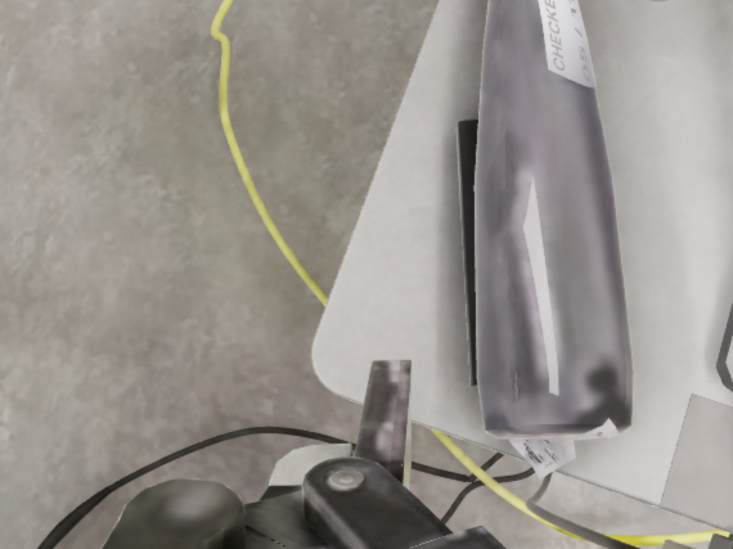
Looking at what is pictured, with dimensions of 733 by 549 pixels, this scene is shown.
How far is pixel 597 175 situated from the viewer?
29.0 centimetres

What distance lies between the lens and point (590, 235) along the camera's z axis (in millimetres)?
283

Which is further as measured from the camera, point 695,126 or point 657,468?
point 695,126

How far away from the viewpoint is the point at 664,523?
1.01 meters

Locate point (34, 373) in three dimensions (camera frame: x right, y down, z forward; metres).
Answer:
(-0.388, 0.115, 1.092)

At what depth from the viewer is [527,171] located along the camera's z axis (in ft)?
0.93

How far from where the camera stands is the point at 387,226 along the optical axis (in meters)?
0.33

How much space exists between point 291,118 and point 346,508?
104.6 centimetres

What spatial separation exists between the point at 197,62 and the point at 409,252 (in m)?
0.90

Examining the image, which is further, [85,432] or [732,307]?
[85,432]

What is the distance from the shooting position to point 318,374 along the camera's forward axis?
32.1 centimetres

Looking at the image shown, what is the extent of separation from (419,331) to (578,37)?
0.11m

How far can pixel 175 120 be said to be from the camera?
3.737ft

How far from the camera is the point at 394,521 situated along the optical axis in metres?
0.11

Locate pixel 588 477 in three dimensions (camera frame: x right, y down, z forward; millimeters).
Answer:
(75, 69, 307)

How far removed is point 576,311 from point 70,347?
0.92 m

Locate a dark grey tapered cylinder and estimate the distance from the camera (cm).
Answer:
(529, 248), 27.6 cm

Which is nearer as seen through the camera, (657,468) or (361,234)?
(657,468)
